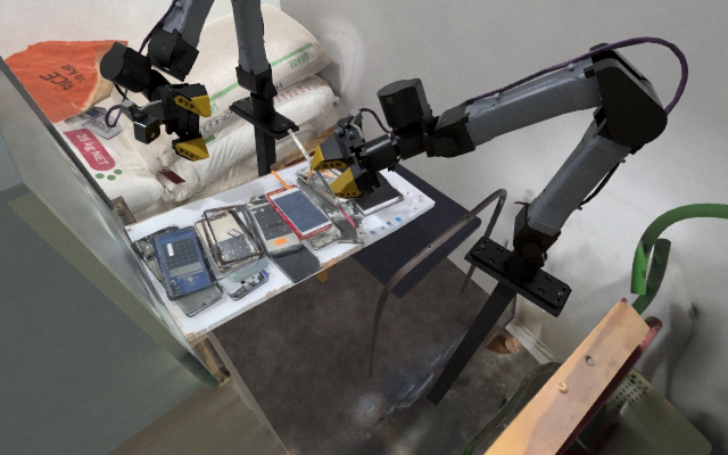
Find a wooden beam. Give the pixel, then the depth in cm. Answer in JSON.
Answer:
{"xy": [584, 379], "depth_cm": 64.8}

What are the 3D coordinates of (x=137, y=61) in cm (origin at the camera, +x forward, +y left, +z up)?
(71.2, 42.2, 30.8)

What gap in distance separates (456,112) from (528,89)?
113mm

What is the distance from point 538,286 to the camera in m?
0.771

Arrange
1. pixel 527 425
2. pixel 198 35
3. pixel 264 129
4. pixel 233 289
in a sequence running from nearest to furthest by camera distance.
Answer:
pixel 527 425 < pixel 233 289 < pixel 198 35 < pixel 264 129

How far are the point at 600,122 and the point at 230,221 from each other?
68.4cm

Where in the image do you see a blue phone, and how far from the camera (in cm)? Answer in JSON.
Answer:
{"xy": [184, 264], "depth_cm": 70.3}

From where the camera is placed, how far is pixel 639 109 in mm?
490

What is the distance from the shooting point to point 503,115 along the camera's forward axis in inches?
22.61

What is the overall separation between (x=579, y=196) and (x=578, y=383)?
314mm

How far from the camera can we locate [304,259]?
75.8 cm

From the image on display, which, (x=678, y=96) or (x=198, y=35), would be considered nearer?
(x=678, y=96)

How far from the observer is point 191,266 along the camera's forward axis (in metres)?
0.701

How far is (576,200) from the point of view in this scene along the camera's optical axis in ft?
2.049

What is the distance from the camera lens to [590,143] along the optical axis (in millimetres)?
556

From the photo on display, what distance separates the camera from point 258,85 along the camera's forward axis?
98.8 centimetres

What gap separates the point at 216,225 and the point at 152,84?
0.301 m

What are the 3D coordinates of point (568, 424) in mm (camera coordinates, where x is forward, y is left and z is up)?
(604, -322, -311)

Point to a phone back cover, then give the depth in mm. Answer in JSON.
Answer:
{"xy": [226, 226], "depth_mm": 784}
